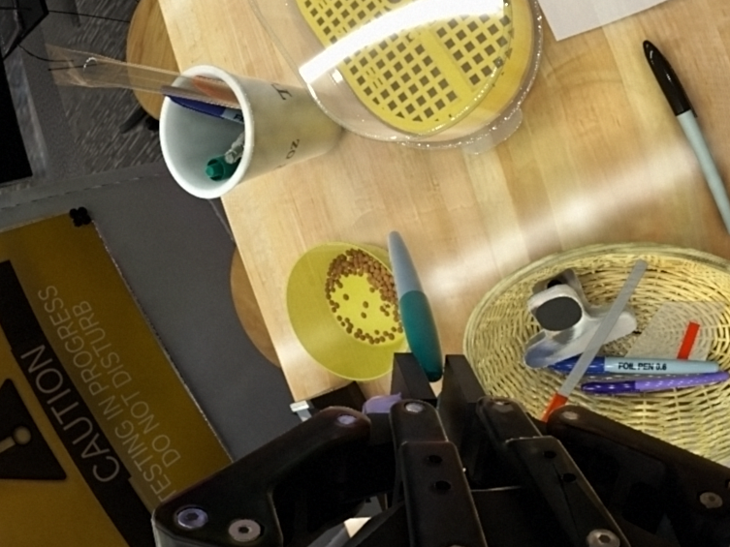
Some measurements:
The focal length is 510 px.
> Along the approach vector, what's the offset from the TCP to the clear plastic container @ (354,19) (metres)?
0.184 metres
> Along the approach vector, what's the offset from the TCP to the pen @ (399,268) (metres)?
0.061 metres
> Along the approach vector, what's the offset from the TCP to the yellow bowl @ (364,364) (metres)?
0.252 metres
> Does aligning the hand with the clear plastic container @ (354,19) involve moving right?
no
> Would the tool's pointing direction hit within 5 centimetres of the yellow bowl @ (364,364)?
no
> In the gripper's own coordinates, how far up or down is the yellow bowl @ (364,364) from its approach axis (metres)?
down by 0.100 metres
